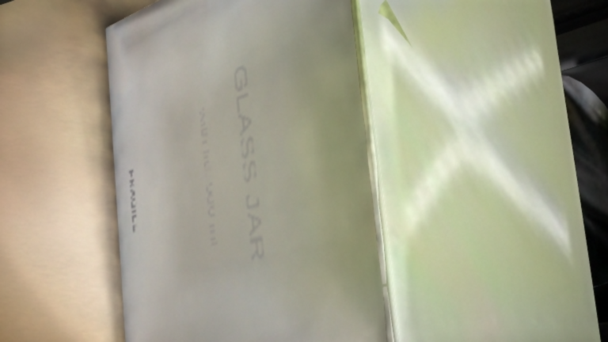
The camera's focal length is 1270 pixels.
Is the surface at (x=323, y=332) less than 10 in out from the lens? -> no
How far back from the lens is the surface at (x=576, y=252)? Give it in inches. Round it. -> 19 in
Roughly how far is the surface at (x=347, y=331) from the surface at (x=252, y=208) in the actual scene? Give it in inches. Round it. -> 3 in
